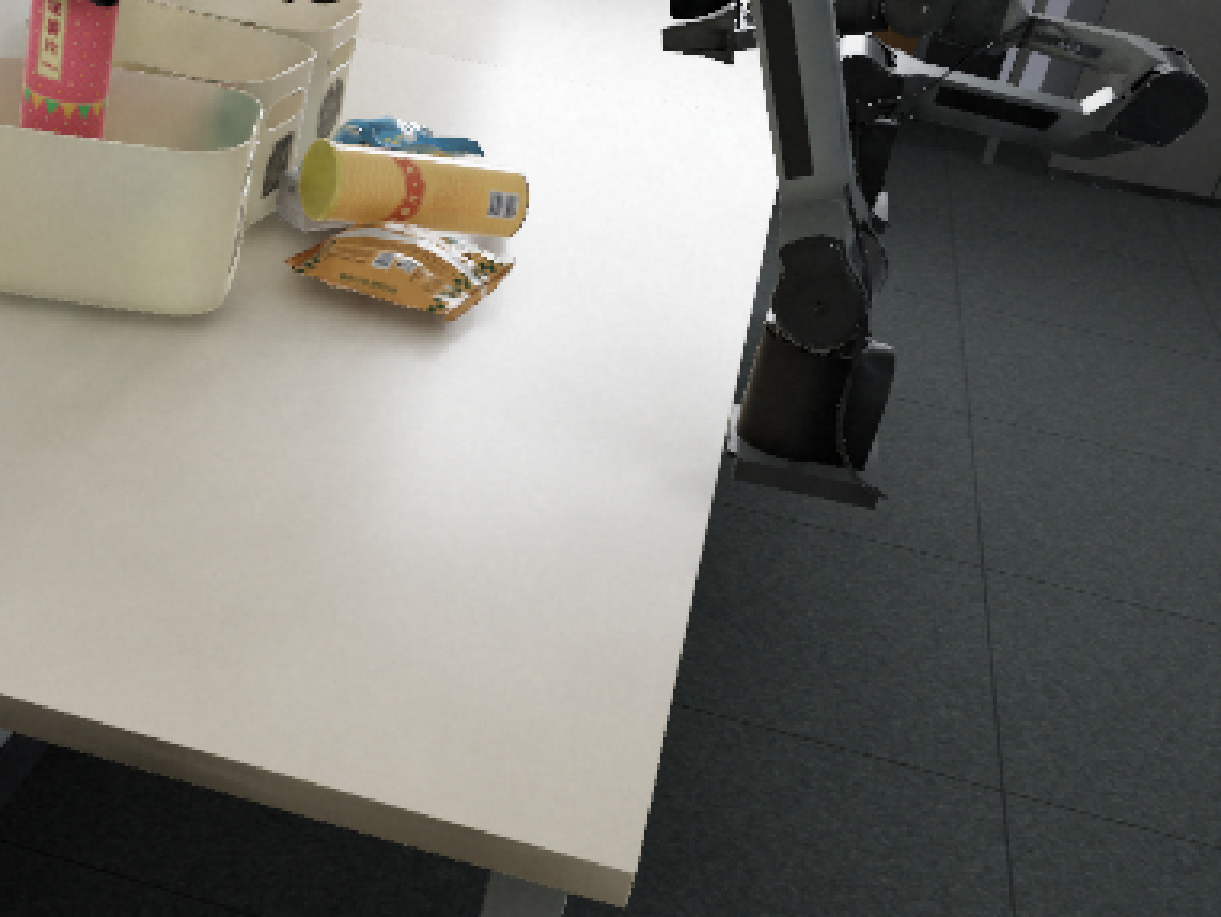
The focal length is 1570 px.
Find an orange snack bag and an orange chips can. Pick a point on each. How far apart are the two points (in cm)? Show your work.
Orange snack bag: pixel (389, 264), depth ≈ 131.9 cm
Orange chips can: pixel (463, 184), depth ≈ 142.4 cm
Gap in the image plane ≈ 11.6 cm
Depth gap = 142.4 - 131.9 = 10.5 cm
Total distance = √(gap in the image plane² + depth gap²) = √(11.6² + 10.5²) = 15.6 cm
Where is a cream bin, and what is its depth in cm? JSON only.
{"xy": [30, 213], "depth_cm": 121.2}
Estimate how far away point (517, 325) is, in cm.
134.1
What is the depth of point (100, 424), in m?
1.110
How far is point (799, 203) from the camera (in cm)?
102.9
